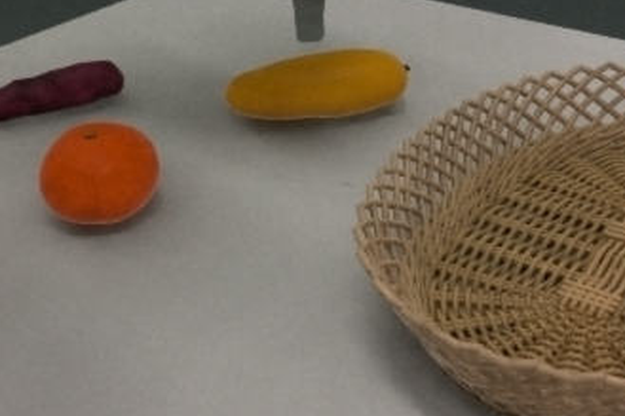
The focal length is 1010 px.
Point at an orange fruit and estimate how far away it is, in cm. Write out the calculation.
Position in the image: (103, 158)
Edges: (40, 172), (159, 172)
Apparent span = 159 - 40 = 119 px
True span ≈ 7.2 cm
Distance = focal length · true span / apparent span = 1010 · 7.2 / 119 = 61.1 cm
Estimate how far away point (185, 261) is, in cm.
58.5
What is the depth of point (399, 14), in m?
0.90
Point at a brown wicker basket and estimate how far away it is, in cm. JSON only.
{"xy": [559, 399], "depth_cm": 41.3}
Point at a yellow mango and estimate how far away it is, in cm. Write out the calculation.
Position in the image: (312, 75)
Edges: (226, 100), (406, 73)
Apparent span = √((406 - 226)² + (100 - 73)²) = 182 px
True span ≈ 12.8 cm
Distance = focal length · true span / apparent span = 1010 · 12.8 / 182 = 71.0 cm
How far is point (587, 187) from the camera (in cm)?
59.4
